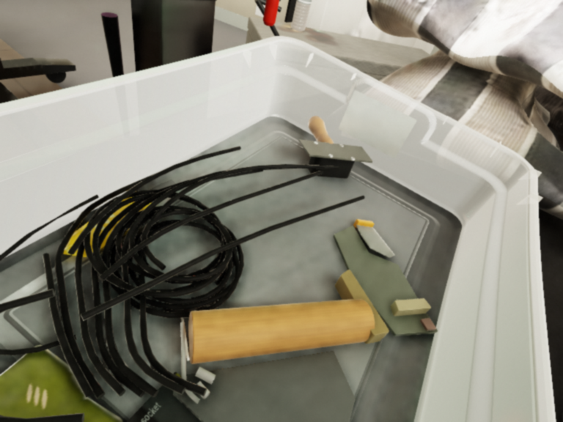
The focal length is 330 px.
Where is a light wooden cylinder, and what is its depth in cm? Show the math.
Position in the image: (289, 329)
Edges: (188, 326), (373, 304)
Size in pixels = √((373 − 188)² + (326 − 304)²) = 186 px
Physical size ≈ 16.2 cm
Distance from the camera = focal length × physical size ÷ size in pixels = 330 × 16.2 ÷ 186 = 28.7 cm
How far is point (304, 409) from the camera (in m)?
0.248
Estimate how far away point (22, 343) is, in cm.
24.0
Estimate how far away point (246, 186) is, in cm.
42.3
